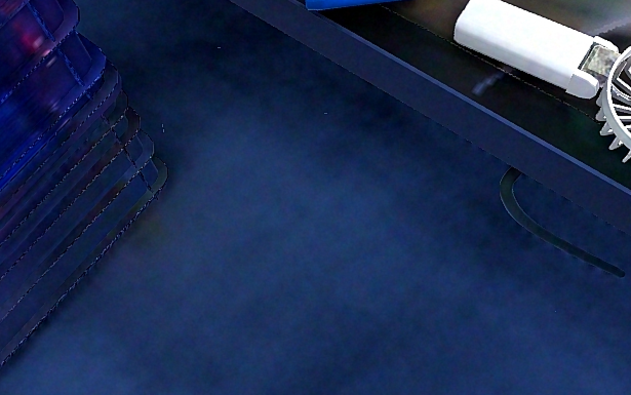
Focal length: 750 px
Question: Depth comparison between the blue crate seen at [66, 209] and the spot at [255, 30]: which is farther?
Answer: the spot at [255, 30]

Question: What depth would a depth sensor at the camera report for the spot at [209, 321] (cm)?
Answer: 108.8 cm

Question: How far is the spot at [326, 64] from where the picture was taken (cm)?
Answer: 124.2 cm

